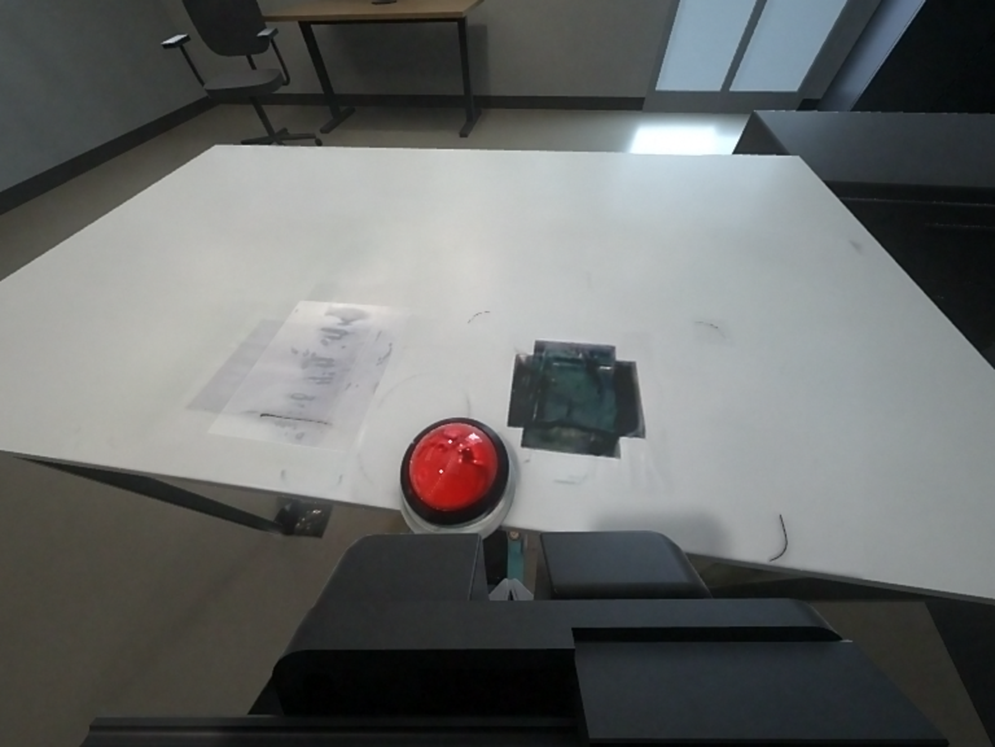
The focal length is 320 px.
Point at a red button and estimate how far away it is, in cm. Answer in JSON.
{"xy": [468, 492], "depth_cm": 27.2}
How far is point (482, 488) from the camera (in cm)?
27.8
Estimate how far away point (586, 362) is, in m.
0.410
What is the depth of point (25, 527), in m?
1.033
